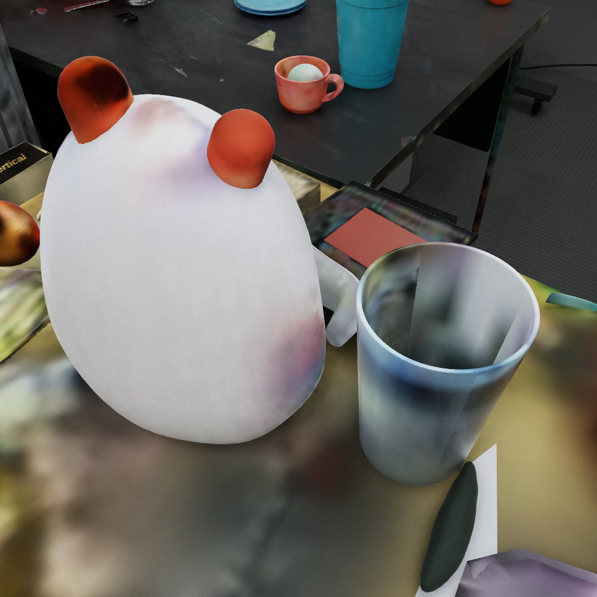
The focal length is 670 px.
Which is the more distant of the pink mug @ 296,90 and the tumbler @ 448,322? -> The pink mug is more distant.
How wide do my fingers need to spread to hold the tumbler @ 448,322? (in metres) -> Maybe 0.082 meters.
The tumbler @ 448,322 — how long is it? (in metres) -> About 0.137 meters.
